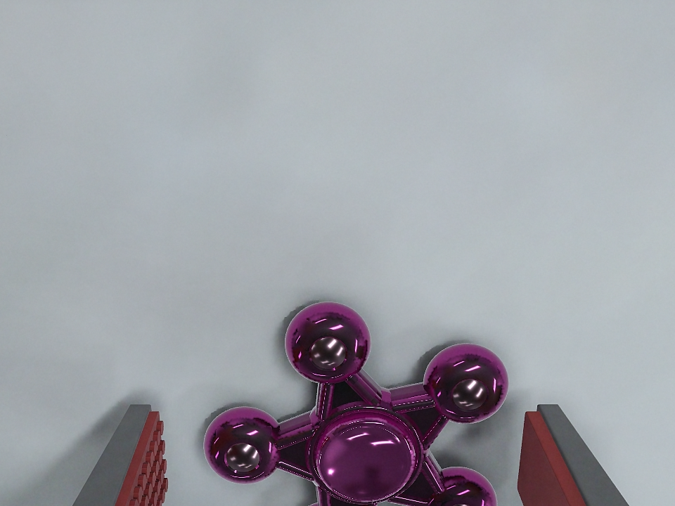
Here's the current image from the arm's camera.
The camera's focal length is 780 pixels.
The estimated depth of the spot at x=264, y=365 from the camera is 19 centimeters.
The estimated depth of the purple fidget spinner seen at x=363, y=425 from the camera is 18 centimeters.
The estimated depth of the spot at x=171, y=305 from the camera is 18 centimeters.
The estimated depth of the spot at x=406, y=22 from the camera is 16 centimeters.
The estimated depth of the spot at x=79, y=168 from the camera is 17 centimeters.
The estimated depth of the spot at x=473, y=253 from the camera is 18 centimeters.
